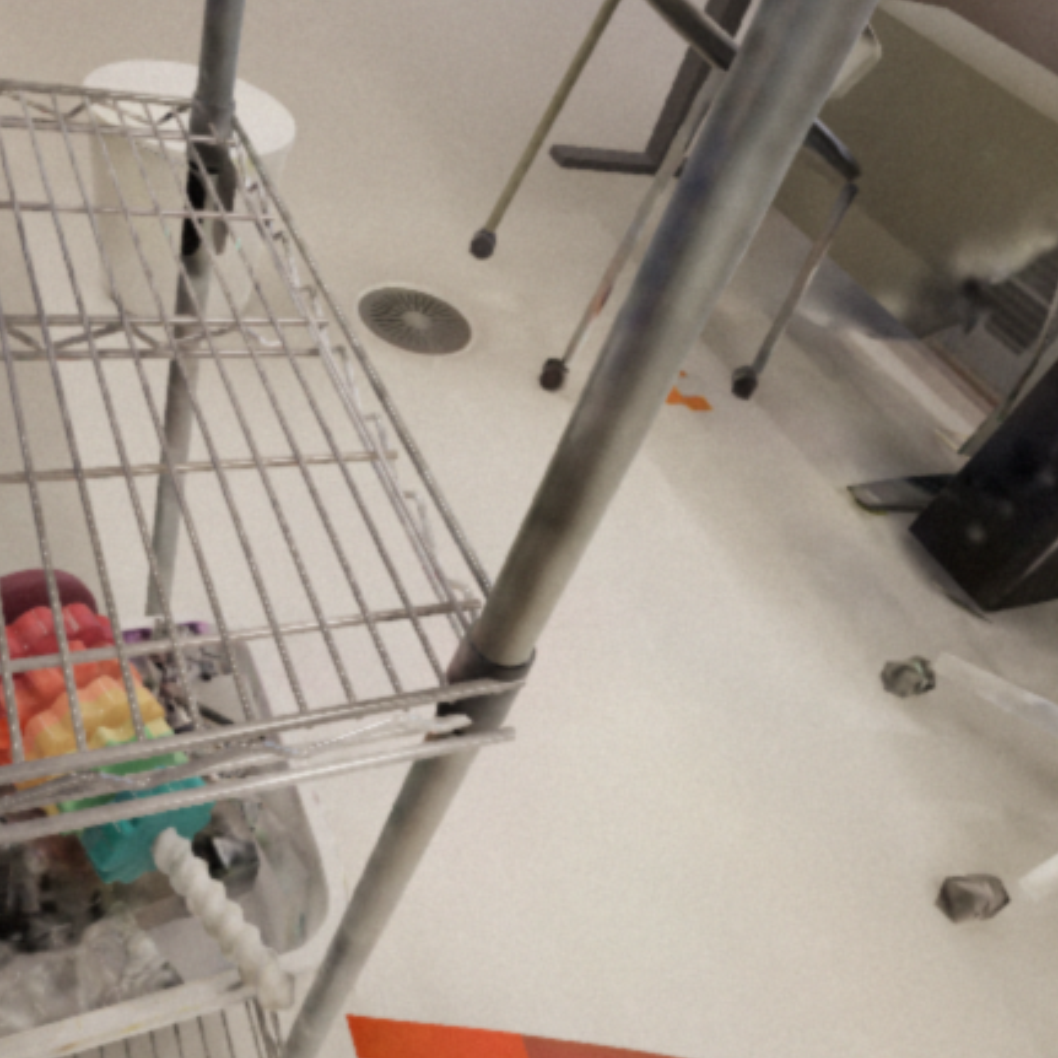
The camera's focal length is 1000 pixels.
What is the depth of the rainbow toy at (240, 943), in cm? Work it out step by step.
Physical size ≈ 15.7 cm
Edge pixels: (157, 836), (291, 1008)
Size in pixels = √((291 − 157)² + (1008 − 836)²) = 218 px
Distance from the camera = focal length × physical size ÷ size in pixels = 1000 × 15.7 ÷ 218 = 72.0 cm
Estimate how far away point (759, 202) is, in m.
0.266
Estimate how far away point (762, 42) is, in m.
0.243
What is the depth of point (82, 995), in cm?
72.0
